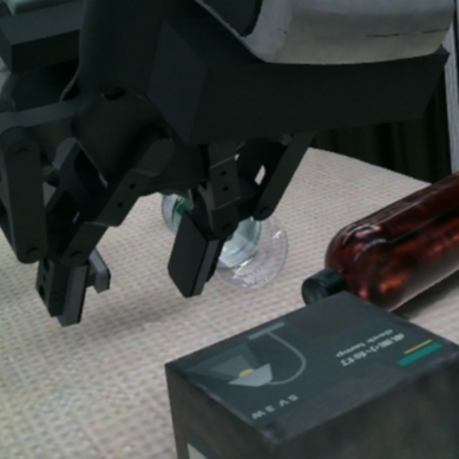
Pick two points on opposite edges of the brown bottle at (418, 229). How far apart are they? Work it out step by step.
Actual size ≈ 6.4 cm
Opposite edges: (399, 199), (447, 276)
Size in the image = sqrt((447 - 399)^2 + (276 - 199)^2) = 91 px
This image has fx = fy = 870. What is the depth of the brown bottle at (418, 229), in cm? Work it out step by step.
Distance = focal length * actual size / size in the image = 870 * 6.4 / 91 = 61.2 cm
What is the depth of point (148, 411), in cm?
52.3
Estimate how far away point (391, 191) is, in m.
0.859
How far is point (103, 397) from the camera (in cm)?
54.6
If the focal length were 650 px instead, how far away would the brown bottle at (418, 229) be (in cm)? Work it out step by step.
Distance = focal length * actual size / size in the image = 650 * 6.4 / 91 = 45.7 cm
